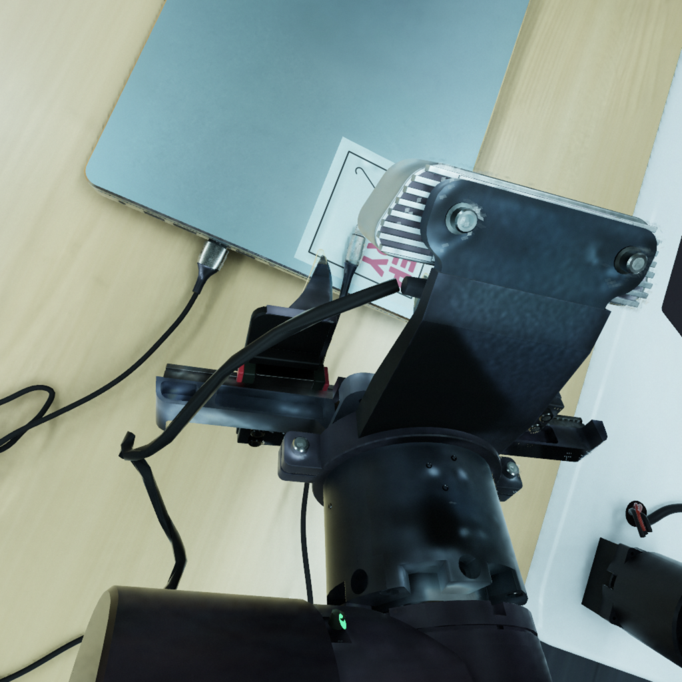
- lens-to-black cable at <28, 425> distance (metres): 0.260
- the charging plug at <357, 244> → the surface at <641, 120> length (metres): 0.295
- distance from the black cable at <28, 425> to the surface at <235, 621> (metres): 0.229
